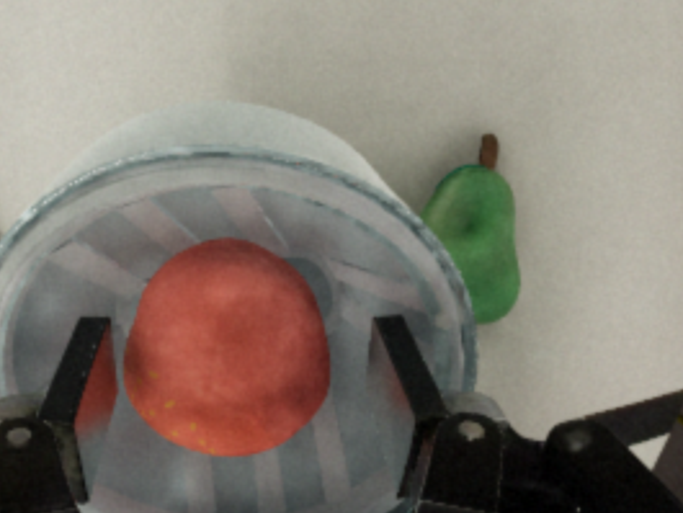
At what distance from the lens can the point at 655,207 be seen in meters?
0.365

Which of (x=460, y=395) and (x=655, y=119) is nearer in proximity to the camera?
(x=460, y=395)

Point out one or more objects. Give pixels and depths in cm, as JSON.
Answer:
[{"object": "toy fruit", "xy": [235, 308], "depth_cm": 11.8}]

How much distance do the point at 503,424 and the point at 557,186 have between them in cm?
26.4

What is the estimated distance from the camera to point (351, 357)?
16.6 cm

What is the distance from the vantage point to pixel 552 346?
393mm

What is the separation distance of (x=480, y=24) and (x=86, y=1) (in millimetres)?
201

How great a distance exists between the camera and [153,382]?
12.3 cm

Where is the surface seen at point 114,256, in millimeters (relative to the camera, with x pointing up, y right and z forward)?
(-1, -53, 134)

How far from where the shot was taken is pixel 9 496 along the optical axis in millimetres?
72

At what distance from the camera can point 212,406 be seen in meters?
0.121

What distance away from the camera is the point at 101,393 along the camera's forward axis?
115mm

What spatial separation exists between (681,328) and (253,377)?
0.413 meters

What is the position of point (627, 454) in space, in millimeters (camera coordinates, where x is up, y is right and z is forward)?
(-34, 49, 91)

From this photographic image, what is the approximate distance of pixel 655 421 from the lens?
0.460 meters

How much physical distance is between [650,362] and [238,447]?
1.313ft
